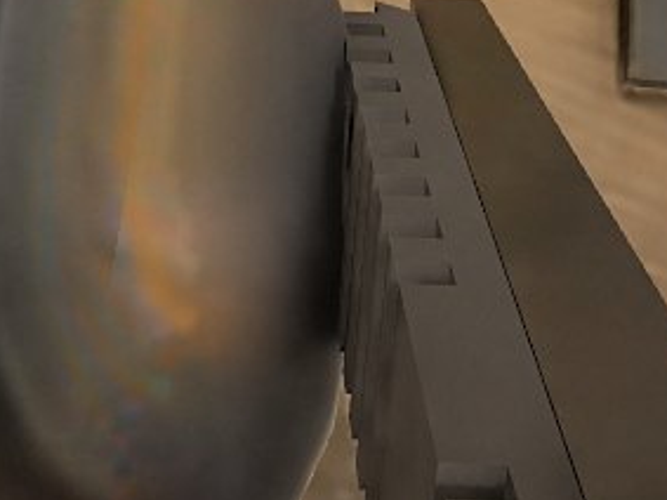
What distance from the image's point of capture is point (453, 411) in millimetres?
56

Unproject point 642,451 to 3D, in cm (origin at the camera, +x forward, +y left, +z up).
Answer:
(5.5, -0.9, -0.6)

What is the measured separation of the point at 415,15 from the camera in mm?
94

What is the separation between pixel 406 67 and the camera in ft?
0.283

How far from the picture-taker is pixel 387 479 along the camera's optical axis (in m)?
0.065

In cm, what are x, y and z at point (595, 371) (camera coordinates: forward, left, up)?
(5.9, -0.8, -0.4)

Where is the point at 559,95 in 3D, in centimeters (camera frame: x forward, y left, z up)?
(17.1, -2.0, 1.4)

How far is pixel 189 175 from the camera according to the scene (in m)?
0.079

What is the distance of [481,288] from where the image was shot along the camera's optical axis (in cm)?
6.5

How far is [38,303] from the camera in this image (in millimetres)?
77

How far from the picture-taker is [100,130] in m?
0.079

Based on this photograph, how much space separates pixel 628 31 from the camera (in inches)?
6.69
